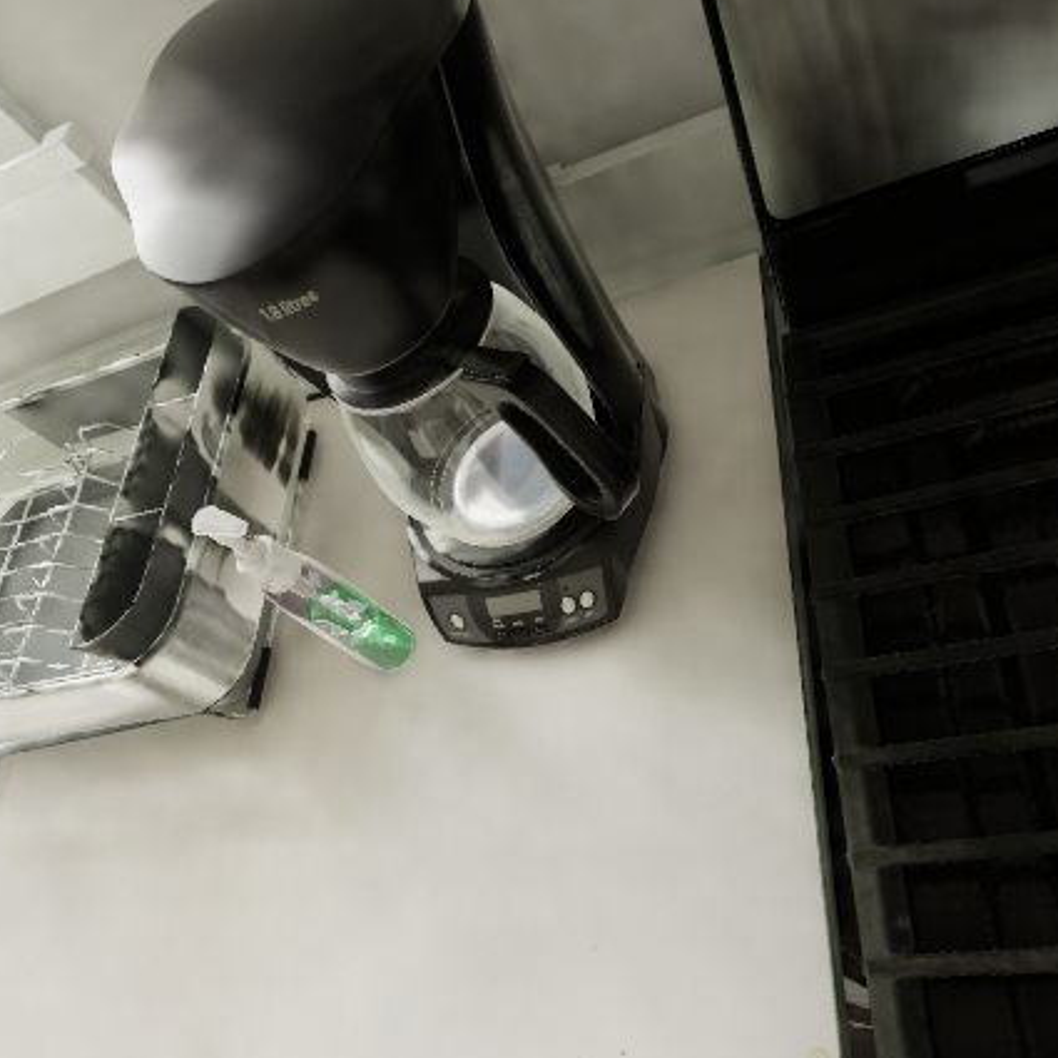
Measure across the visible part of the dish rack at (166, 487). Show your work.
Real size ≈ 6.1 cm
Edges: (125, 474), (203, 499)
Apparent size = √((203 - 125)² + (499 - 474)²) = 82 px
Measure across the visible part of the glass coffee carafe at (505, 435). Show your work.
Real size ≈ 13.9 cm
Edges: (403, 510), (584, 378)
Apparent size = √((584 - 403)² + (510 - 378)²) = 224 px
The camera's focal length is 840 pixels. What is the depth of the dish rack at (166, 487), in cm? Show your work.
Depth = focal length × real size / apparent size = 840 × 6.1 / 82 = 62.5 cm
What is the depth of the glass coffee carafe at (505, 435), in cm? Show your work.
Depth = focal length × real size / apparent size = 840 × 13.9 / 224 = 52.1 cm
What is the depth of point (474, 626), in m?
0.58
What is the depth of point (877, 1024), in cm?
38.4
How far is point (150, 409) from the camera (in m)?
0.63
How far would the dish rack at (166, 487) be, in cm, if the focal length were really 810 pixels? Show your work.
Depth = focal length × real size / apparent size = 810 × 6.1 / 82 = 60.3 cm
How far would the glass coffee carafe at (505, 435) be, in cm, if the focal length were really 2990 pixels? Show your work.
Depth = focal length × real size / apparent size = 2990 × 13.9 / 224 = 185.5 cm
